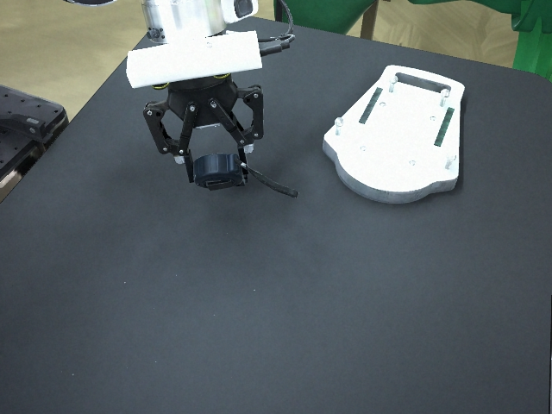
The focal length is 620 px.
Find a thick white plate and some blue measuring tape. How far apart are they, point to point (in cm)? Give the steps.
Thick white plate: at (395, 123), depth ~ 88.8 cm
Blue measuring tape: at (221, 176), depth ~ 73.7 cm
Offset across the image ~ 25.1 cm
Depth offset = 88.8 - 73.7 = 15.1 cm
Distance = sqrt(offset across the image**2 + depth offset**2) = sqrt(25.1**2 + 15.1**2) = 29.3 cm
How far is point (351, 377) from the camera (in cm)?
64.5
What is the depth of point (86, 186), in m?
0.817
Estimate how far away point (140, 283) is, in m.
0.717
